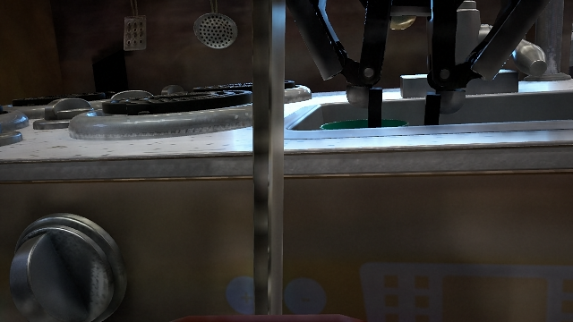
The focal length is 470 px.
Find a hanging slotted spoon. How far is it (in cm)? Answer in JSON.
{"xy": [213, 37], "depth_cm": 51.3}
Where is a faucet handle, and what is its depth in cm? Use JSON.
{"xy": [523, 55], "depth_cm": 34.9}
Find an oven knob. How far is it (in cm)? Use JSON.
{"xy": [77, 271], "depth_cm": 20.8}
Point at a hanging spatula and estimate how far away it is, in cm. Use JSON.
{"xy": [138, 20], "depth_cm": 52.9}
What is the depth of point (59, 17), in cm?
61.0
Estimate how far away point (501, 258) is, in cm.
17.9
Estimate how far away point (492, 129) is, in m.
0.198
